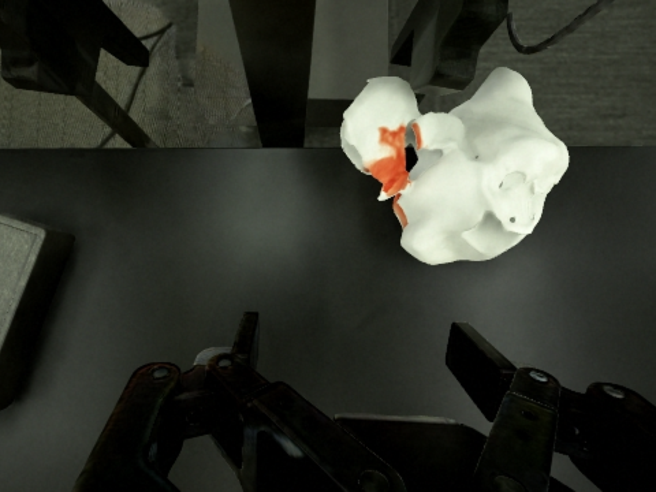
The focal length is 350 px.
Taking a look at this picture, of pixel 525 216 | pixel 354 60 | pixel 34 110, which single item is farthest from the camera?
pixel 34 110

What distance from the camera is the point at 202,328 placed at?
23.5cm

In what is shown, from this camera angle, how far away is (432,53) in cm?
19.1

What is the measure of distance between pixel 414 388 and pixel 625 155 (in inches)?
8.99

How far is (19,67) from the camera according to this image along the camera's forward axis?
0.511 ft

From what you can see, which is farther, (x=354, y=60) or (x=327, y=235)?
(x=354, y=60)

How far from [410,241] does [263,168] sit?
0.381 feet

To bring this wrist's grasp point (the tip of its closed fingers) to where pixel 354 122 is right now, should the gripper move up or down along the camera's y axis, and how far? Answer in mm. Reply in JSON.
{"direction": "up", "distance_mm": 109}

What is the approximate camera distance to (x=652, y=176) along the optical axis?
10.99 inches

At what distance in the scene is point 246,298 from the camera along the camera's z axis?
9.47 inches

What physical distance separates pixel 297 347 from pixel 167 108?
975mm

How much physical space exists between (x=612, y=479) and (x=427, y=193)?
0.457ft

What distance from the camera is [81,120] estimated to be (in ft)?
3.086

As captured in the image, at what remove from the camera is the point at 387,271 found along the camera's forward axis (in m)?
0.253

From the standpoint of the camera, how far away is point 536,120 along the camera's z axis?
207mm

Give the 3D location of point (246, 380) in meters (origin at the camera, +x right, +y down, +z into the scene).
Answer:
(-0.024, 0.039, 0.098)

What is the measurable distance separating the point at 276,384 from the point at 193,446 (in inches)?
7.23

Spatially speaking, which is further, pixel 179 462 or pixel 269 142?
pixel 269 142

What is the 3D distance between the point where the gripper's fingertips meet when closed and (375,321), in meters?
0.081

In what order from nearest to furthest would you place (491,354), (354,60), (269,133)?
(491,354), (269,133), (354,60)

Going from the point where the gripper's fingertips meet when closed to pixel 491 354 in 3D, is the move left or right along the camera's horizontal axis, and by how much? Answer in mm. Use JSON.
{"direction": "right", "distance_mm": 49}

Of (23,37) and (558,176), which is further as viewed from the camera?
(558,176)

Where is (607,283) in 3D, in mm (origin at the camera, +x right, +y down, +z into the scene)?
(193, 26, 267)

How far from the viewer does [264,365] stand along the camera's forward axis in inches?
9.33

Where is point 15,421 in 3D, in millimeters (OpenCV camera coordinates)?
(-213, 120, 216)

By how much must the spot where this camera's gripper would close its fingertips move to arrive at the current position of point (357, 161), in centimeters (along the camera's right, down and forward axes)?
(0.7, -8.8, 4.0)

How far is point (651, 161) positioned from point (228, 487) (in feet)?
1.232
